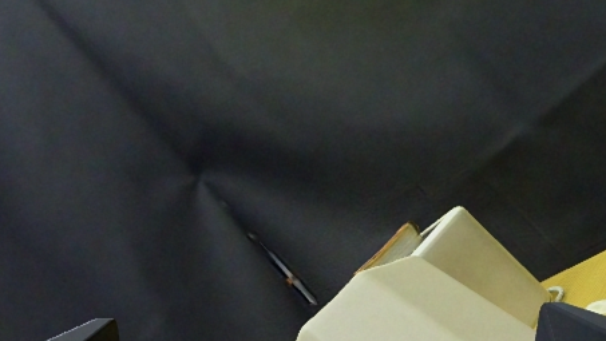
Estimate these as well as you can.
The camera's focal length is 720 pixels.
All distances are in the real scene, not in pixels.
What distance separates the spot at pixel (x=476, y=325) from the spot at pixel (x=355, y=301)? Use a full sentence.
A straight line from the spot at pixel (x=476, y=325) to the spot at pixel (x=355, y=301) would be 36 millimeters long.
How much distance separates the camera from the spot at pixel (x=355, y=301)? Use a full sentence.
In this image, the depth of the spot at pixel (x=355, y=301) is roughly 217 millimeters.
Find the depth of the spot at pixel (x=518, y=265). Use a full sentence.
The estimated depth of the spot at pixel (x=518, y=265) from the camera is 839 millimeters.
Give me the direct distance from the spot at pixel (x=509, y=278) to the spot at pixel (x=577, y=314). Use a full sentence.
Measured point to point, the spot at pixel (x=509, y=278) and the spot at pixel (x=577, y=314) are 773 millimeters apart.
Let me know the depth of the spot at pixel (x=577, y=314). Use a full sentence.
The range from the camera to the spot at pixel (x=577, y=314) is 81 millimeters.
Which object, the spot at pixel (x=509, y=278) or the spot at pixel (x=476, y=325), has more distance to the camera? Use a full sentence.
Of the spot at pixel (x=509, y=278) and the spot at pixel (x=476, y=325), the camera is farther from the spot at pixel (x=509, y=278).
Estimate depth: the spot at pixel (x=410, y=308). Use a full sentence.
The spot at pixel (x=410, y=308) has a depth from the camera of 210 millimeters.
